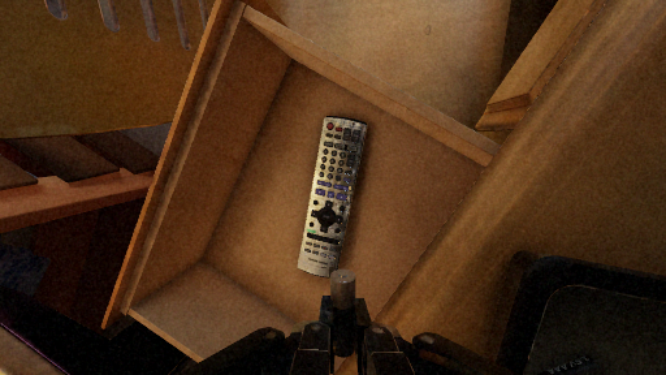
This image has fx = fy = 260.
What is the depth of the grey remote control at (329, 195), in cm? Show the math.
Actual size ≈ 19.3 cm
Edges: (314, 274), (346, 117)
Size in the image = sqrt((346 - 314)^2 + (274 - 117)^2) = 160 px
Distance from the camera = focal length * actual size / size in the image = 260 * 19.3 / 160 = 31.4 cm
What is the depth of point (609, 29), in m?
0.128
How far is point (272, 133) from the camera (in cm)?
33.5
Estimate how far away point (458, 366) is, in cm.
8.9
